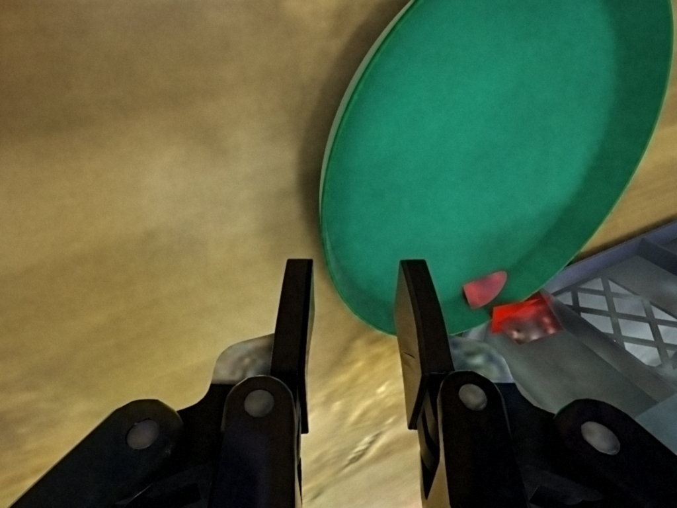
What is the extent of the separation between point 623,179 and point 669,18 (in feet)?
0.264

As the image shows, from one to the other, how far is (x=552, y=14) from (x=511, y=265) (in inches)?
5.38

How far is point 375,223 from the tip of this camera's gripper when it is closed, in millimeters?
75

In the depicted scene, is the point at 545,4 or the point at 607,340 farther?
the point at 607,340

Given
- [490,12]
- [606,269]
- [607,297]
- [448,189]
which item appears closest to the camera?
[490,12]

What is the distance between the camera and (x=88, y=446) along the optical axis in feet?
0.199

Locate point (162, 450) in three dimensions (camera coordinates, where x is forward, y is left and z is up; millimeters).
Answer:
(60, 27, -30)

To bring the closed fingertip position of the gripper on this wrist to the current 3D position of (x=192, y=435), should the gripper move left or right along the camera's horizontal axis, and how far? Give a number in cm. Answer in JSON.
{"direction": "left", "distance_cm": 3.0}

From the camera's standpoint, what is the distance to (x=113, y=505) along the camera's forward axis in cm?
5.6

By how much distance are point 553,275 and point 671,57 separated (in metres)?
0.119

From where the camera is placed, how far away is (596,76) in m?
0.189

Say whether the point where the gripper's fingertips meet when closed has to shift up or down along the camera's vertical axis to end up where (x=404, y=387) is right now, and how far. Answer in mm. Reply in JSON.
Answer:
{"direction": "down", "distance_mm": 24}

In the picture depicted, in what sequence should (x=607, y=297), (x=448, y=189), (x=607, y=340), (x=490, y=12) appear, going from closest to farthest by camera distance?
(x=490, y=12) → (x=448, y=189) → (x=607, y=340) → (x=607, y=297)

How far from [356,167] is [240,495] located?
129mm

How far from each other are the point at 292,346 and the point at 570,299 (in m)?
0.296

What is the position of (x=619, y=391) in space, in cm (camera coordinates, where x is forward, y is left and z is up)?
(20.8, -15.0, -7.3)

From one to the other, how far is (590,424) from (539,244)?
201mm

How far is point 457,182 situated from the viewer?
188mm

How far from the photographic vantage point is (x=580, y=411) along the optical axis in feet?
0.214

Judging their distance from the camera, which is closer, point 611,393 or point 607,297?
point 611,393

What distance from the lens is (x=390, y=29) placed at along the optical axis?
0.392 ft

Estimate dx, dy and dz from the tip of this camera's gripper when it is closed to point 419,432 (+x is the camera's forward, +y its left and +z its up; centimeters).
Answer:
(-2.9, -1.3, -2.9)

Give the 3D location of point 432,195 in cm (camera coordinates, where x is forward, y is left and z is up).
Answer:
(18.6, -4.5, 2.8)

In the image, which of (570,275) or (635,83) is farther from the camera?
(570,275)

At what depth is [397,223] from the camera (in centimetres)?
18.7

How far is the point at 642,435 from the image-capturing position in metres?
0.062

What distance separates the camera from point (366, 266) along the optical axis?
19.4 cm
